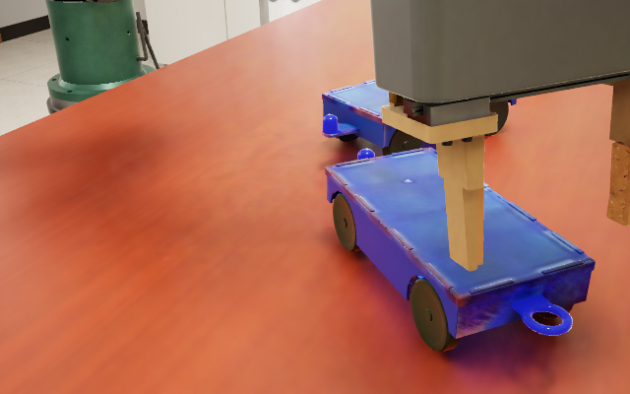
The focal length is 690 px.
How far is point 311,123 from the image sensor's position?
23.80 inches

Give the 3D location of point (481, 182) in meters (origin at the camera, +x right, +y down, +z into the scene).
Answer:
(0.062, -0.005, 0.254)

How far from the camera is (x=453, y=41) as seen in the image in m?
0.218

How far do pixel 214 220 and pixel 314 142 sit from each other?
0.479 feet

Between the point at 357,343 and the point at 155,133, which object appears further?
the point at 155,133

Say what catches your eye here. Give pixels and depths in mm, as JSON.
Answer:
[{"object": "blue carriage", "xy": [368, 189], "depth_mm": 387}]

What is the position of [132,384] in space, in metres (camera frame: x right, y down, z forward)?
(-0.083, 0.086, 0.313)

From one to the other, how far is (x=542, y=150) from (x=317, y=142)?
0.180 metres

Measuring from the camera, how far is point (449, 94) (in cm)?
22.3

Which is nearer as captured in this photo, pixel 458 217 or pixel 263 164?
pixel 458 217

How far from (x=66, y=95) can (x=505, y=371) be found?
2.180ft

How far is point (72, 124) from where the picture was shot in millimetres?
615

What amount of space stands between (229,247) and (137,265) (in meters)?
0.055

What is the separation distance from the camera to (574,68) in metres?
0.239

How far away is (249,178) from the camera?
0.506m

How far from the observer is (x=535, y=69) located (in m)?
0.233

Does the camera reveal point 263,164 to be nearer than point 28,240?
No

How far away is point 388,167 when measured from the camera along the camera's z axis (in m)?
0.413
